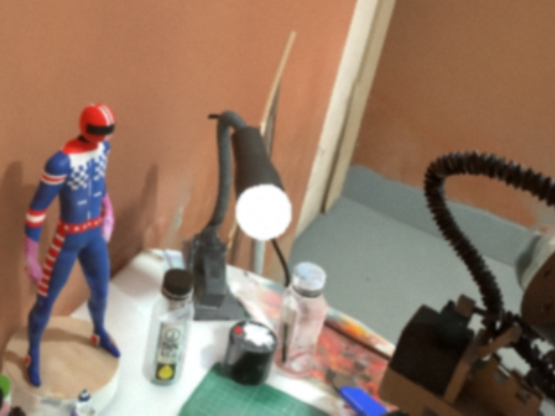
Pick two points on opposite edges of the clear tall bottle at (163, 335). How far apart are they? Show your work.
Actual span ≈ 4.8 cm
Edge pixels: (148, 332), (188, 340)
Span in the image = √((188 − 148)² + (340 − 332)²) = 41 px
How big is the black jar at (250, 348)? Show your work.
Actual span ≈ 7.8 cm
Edge pixels: (241, 385), (257, 322)
Span in the image = √((257 − 241)² + (385 − 322)²) = 65 px
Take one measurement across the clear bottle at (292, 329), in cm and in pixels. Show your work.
Actual span ≈ 5.1 cm
Edge pixels: (277, 326), (317, 335)
Span in the image = √((317 − 277)² + (335 − 326)²) = 41 px
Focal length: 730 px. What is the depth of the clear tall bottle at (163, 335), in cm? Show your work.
Distance = focal length × actual span ÷ span in the image = 730 × 4.8 ÷ 41 = 85.5 cm
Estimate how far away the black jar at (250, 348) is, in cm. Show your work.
Distance = focal length × actual span ÷ span in the image = 730 × 7.8 ÷ 65 = 87.6 cm
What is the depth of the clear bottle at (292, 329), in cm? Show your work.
Distance = focal length × actual span ÷ span in the image = 730 × 5.1 ÷ 41 = 90.8 cm
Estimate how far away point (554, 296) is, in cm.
29.0
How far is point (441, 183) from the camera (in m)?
0.313
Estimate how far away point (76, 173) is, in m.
0.696
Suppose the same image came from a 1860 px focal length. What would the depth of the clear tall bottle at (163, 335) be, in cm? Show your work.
Distance = focal length × actual span ÷ span in the image = 1860 × 4.8 ÷ 41 = 217.8 cm
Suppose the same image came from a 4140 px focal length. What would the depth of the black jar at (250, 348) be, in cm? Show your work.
Distance = focal length × actual span ÷ span in the image = 4140 × 7.8 ÷ 65 = 496.8 cm
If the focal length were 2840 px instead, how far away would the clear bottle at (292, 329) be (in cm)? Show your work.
Distance = focal length × actual span ÷ span in the image = 2840 × 5.1 ÷ 41 = 353.3 cm
